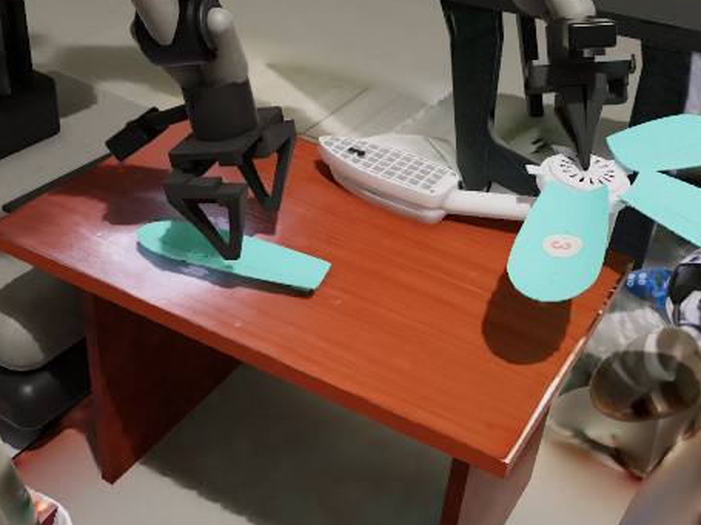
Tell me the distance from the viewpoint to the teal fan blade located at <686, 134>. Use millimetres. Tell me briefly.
The depth is 963mm.
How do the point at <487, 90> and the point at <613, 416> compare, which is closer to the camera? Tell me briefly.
The closer one is the point at <613, 416>.
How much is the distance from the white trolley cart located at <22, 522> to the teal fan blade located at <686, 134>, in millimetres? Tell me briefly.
About 788mm apart.
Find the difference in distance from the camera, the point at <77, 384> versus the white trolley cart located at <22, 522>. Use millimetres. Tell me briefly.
649mm more distance.
